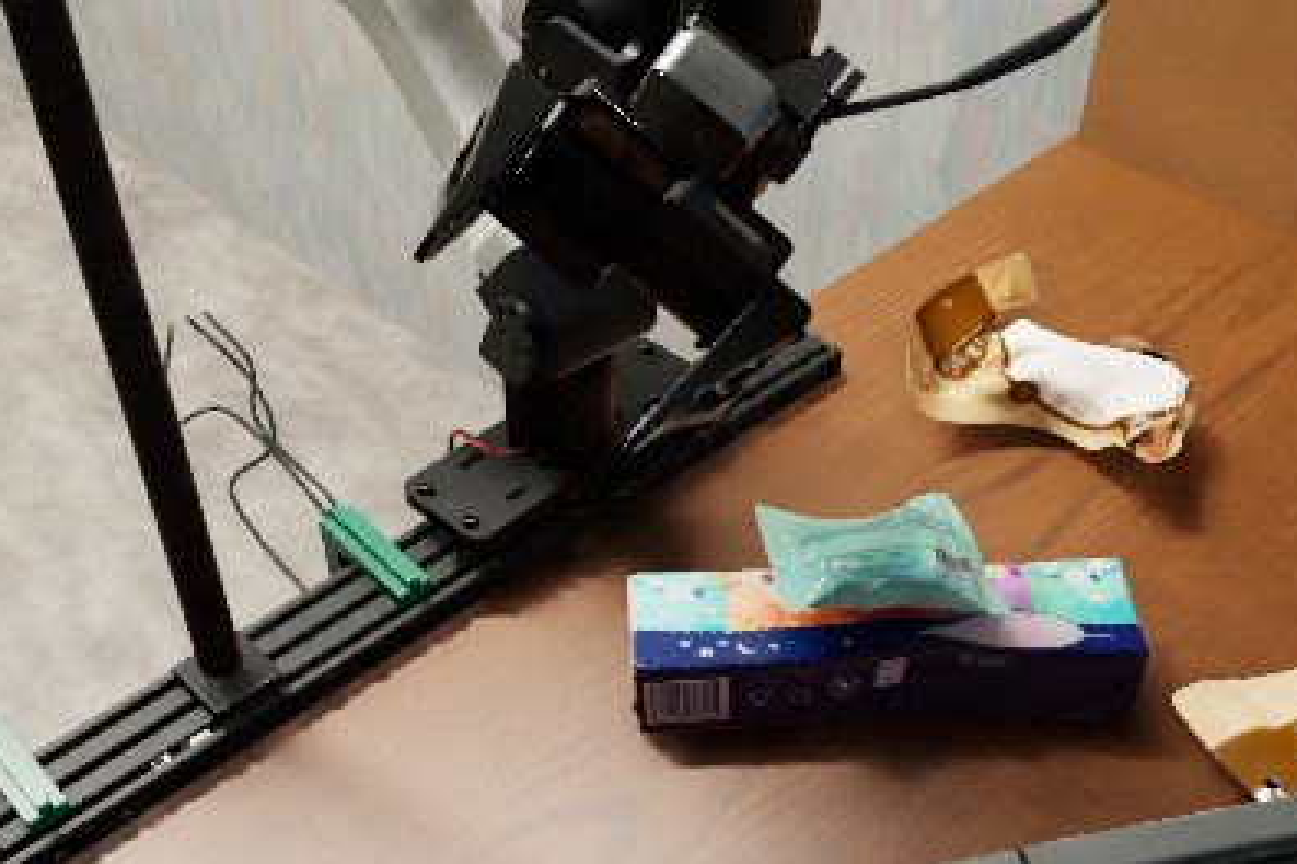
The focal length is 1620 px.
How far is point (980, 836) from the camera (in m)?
0.820
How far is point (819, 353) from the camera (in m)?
1.069
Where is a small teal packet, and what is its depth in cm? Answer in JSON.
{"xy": [930, 530], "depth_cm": 82.5}
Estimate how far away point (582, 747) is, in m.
0.865
